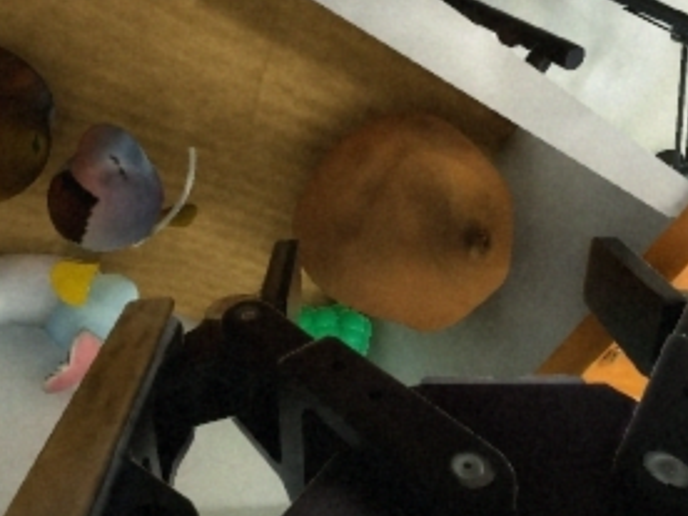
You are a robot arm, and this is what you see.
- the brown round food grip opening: 2.9 in.
